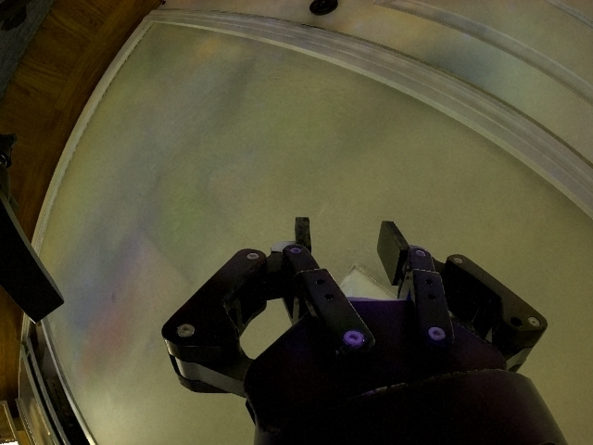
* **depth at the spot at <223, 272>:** 0.105 m
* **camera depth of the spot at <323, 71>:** 0.457 m
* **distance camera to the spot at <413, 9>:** 0.412 m
